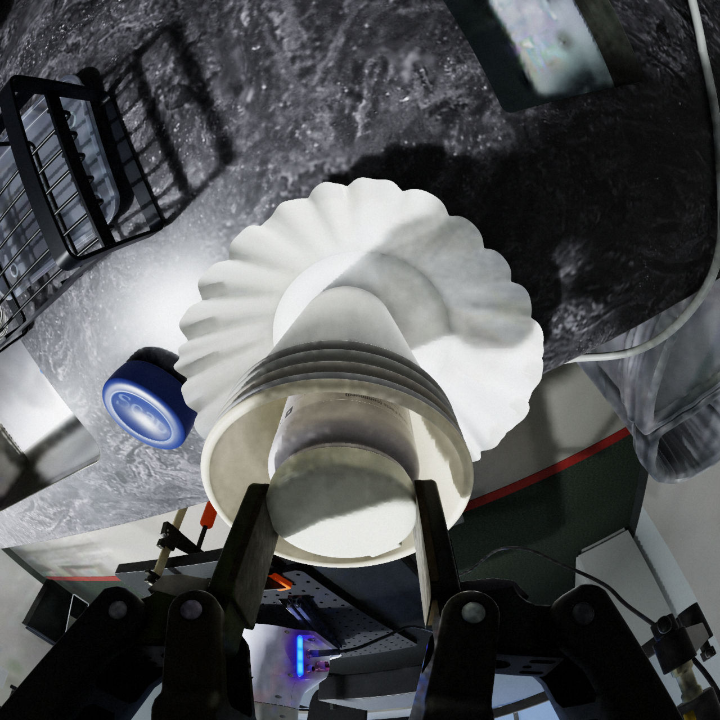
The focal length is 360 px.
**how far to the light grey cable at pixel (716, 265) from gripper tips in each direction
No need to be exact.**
Right: 11 in, up: 3 in and forward: 5 in.

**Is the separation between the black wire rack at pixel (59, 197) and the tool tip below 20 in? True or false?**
True.

